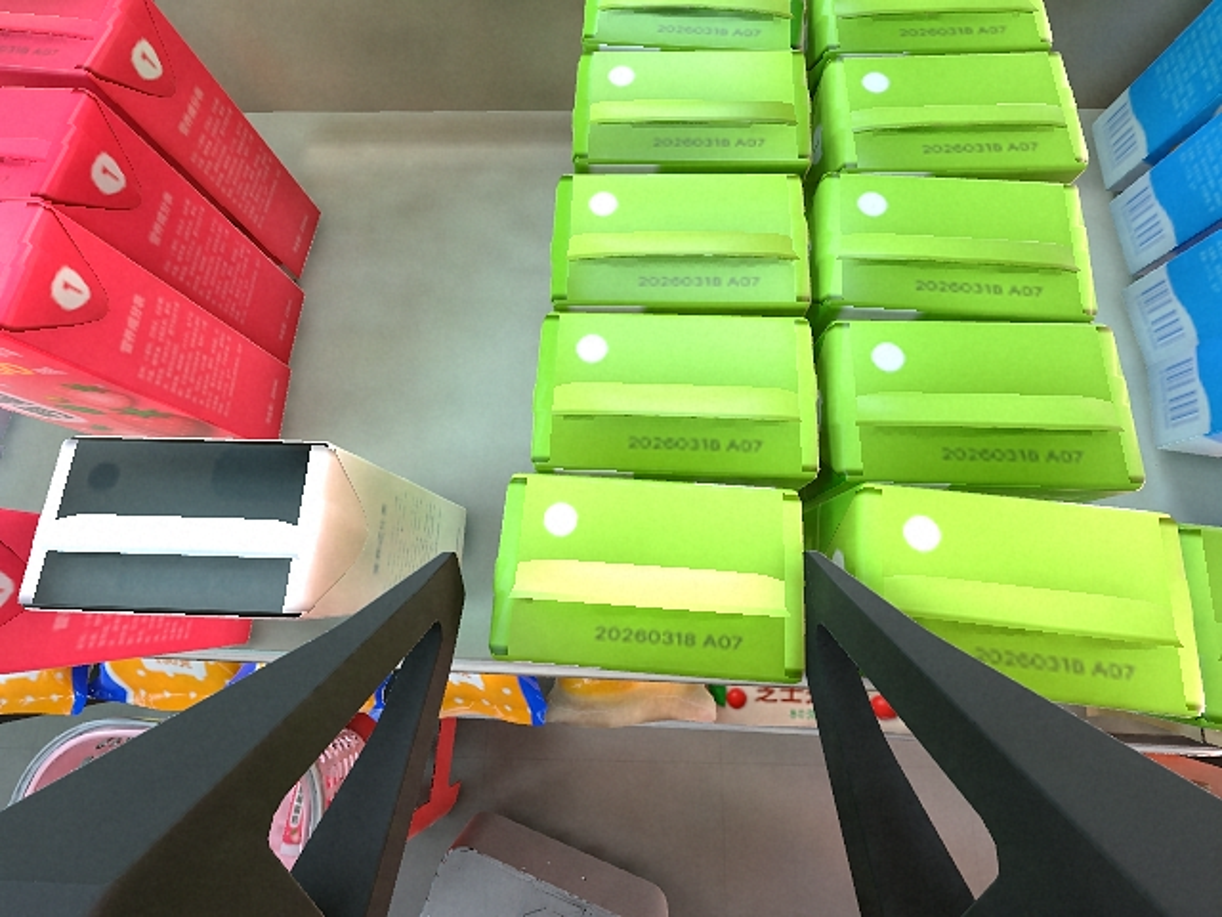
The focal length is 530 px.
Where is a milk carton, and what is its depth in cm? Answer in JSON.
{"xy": [268, 505], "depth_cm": 11.7}
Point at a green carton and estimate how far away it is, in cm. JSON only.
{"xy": [686, 98], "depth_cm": 14.5}
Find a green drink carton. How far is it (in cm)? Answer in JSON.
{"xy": [573, 553], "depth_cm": 11.1}
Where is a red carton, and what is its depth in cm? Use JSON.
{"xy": [75, 138], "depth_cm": 14.7}
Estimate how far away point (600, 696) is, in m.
0.33
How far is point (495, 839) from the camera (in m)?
1.15
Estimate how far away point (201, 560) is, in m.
0.12
